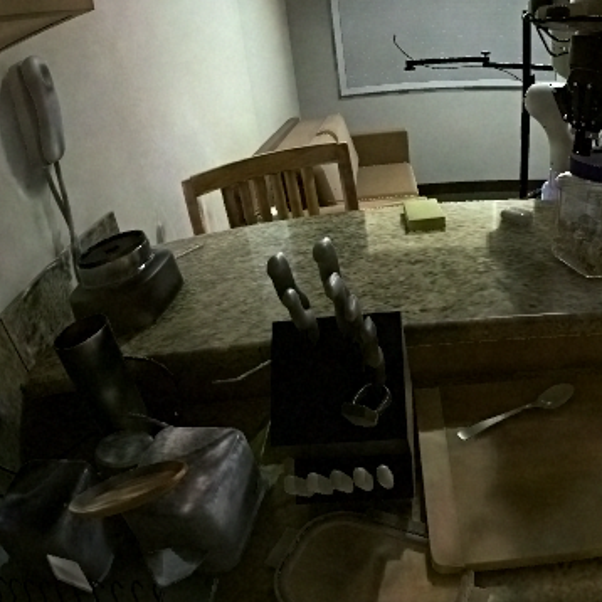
How far back from the lens is the spot at (111, 390)?
63.6 cm
How far back from the lens is the wooden chair at (342, 153)?
145.1 cm
How far back from the lens is the telephone handset at (41, 91)?
82.5 cm
How far back from the lens is the spot at (170, 222)?
151.3 cm
How far back from the lens is the spot at (180, 58)?
164.0 cm
How far back from the lens is the spot at (565, 152)?
123.3 cm
which one is more distant the spot at (12, 56) or the spot at (78, 93)
the spot at (78, 93)
Could you estimate how far the spot at (569, 26) is from the camera?
58.3 cm
